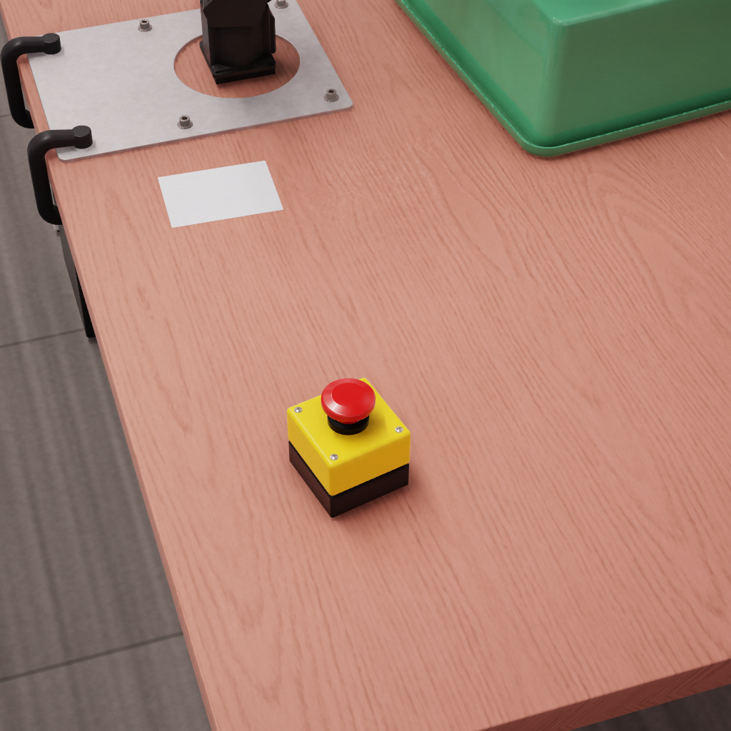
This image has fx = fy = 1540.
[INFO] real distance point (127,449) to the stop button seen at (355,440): 113 cm
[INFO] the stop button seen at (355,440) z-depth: 111 cm
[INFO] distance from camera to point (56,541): 207 cm
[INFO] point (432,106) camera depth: 151 cm
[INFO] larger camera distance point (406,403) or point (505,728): point (406,403)
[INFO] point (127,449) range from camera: 219 cm
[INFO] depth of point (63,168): 144 cm
